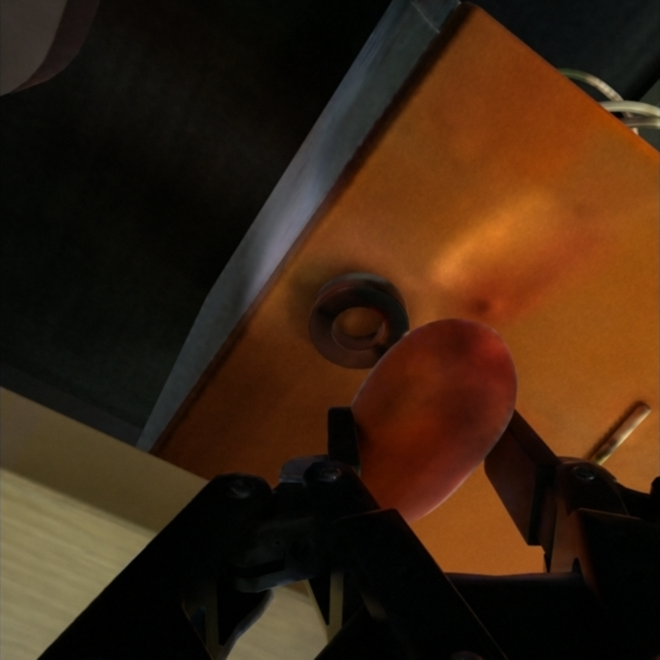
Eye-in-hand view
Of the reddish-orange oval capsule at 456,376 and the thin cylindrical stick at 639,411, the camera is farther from the thin cylindrical stick.
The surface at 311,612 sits 194 mm from the camera.
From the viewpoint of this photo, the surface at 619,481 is 462 mm away.
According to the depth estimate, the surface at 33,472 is 169 mm from the camera.
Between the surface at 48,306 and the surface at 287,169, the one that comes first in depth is the surface at 287,169.
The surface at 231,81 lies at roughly 822 mm from the camera.
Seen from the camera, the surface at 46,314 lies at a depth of 1068 mm.
